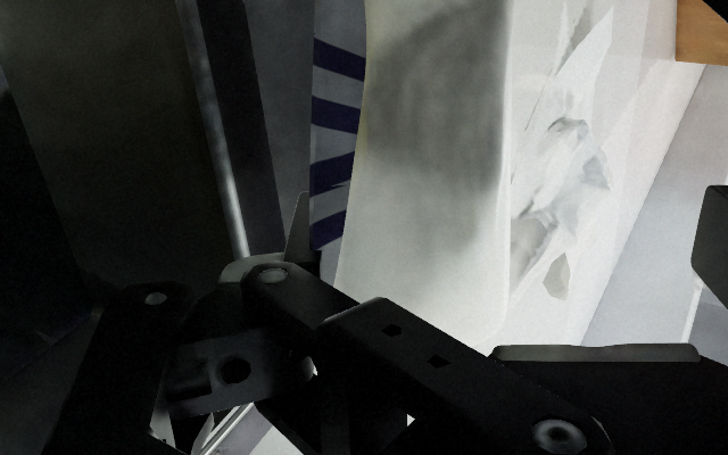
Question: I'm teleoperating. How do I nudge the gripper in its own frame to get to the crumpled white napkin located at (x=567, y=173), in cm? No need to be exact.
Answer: The fingertips will meet the crumpled white napkin located at (x=567, y=173) after a gripper-frame move of 9 cm to the right, 8 cm down and 23 cm forward.

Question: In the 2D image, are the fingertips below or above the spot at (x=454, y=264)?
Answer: In the 2D image, the fingertips are above the spot at (x=454, y=264).

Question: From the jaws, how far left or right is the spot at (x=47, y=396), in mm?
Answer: For the spot at (x=47, y=396): 132 mm to the left.

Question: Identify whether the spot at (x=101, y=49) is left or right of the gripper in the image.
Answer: Pretty sure it's left.

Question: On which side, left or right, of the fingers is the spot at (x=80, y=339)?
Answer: Going by the photo, left.

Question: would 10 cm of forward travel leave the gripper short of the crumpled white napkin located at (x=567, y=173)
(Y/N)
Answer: Y.

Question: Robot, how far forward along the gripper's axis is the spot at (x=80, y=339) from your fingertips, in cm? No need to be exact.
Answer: Roughly 3 cm.

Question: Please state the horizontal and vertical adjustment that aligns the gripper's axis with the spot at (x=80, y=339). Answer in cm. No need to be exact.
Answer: To line the gripper up with the spot at (x=80, y=339) in its own frame, it should move 13 cm to the left and 6 cm down.

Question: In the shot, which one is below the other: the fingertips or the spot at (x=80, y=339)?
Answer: The spot at (x=80, y=339) appears below the fingertips in the shot.

